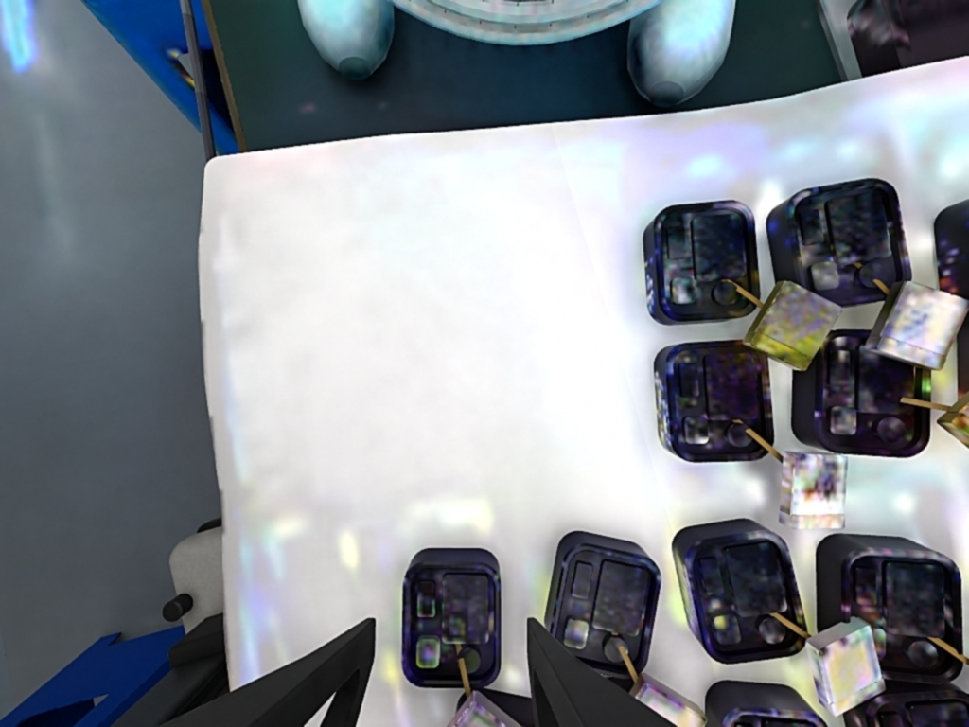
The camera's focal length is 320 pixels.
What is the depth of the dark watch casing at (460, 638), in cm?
12.8
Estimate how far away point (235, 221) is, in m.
0.15
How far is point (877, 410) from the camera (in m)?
0.12
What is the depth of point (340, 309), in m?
0.15
